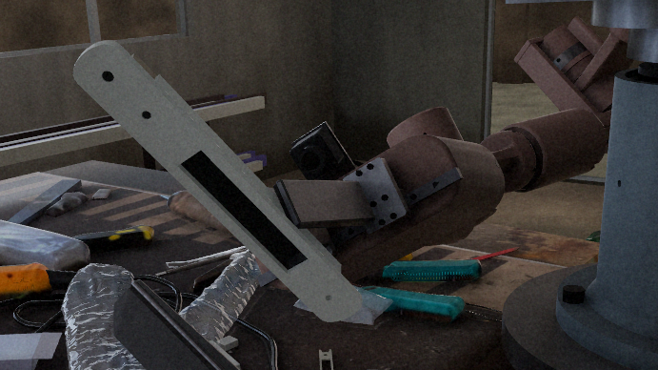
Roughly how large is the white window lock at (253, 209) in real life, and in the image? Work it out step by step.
Real size ≈ 19.2 cm
Endpoints: (87, 48), (357, 311)
Size in the image = √((357 - 87)² + (311 - 48)²) = 377 px
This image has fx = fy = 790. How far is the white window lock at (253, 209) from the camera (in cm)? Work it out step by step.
Distance from the camera = focal length × real size / size in the image = 790 × 19.2 / 377 = 40.2 cm
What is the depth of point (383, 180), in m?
0.465
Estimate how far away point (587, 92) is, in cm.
83.3
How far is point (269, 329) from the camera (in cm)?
82.7
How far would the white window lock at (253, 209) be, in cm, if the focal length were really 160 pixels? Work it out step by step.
Distance from the camera = focal length × real size / size in the image = 160 × 19.2 / 377 = 8.1 cm
